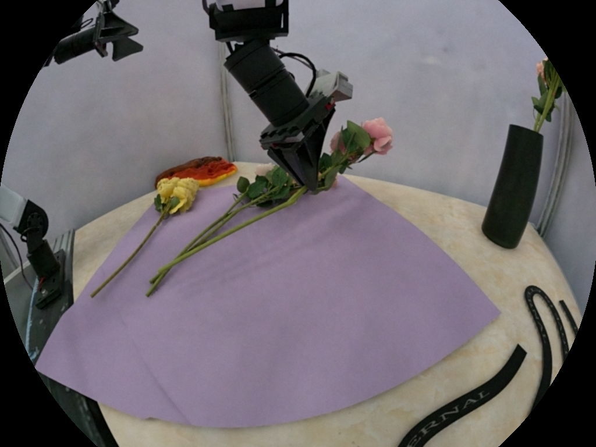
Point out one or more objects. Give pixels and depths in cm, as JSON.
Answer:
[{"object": "pink flowers", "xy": [343, 155], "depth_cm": 31.1}, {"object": "yellow flowers", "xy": [164, 187], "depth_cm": 39.8}, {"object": "black vase", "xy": [502, 227], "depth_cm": 23.4}, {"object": "white peony spray", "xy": [251, 191], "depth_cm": 42.9}]

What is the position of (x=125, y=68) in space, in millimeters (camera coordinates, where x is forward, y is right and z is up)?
(377, -581, 522)

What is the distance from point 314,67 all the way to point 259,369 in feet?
1.090

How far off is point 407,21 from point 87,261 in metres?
0.933

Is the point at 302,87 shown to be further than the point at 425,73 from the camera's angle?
Yes

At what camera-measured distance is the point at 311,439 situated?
0.086 m

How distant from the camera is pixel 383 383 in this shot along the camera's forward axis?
0.381ft

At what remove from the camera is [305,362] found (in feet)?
0.462

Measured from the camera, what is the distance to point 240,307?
0.195m

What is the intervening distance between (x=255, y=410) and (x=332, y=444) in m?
0.061

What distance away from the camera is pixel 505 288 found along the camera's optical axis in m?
0.169

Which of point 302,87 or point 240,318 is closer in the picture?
point 240,318

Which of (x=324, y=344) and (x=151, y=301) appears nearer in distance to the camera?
(x=324, y=344)

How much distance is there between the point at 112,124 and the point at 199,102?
366mm

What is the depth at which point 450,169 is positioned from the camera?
43.9 cm

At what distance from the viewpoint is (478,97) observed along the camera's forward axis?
0.305m

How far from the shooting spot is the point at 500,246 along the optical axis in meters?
0.242

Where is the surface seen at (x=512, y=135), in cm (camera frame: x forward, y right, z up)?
(18.4, 35.2, 14.5)
